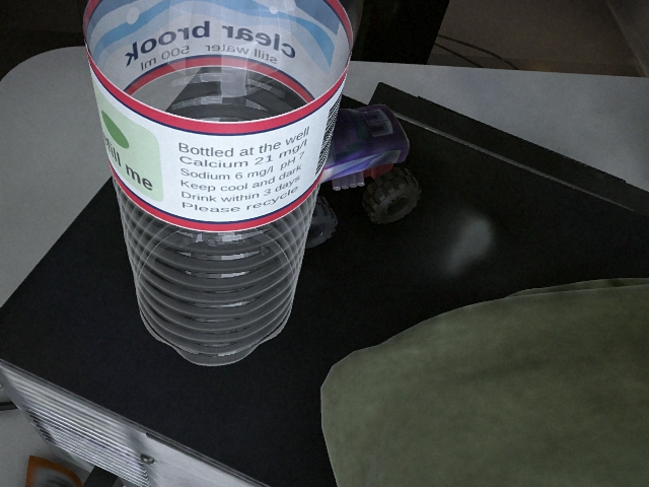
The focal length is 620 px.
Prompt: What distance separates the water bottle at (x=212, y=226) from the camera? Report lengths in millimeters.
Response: 159

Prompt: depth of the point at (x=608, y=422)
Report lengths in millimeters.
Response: 138

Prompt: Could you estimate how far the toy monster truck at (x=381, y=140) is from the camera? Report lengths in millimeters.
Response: 263

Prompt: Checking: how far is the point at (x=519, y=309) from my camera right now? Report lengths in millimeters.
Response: 174

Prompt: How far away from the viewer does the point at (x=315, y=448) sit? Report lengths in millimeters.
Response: 233

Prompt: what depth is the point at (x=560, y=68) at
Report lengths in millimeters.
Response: 1928

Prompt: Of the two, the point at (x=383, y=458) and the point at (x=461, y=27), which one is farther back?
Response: point at (x=461, y=27)

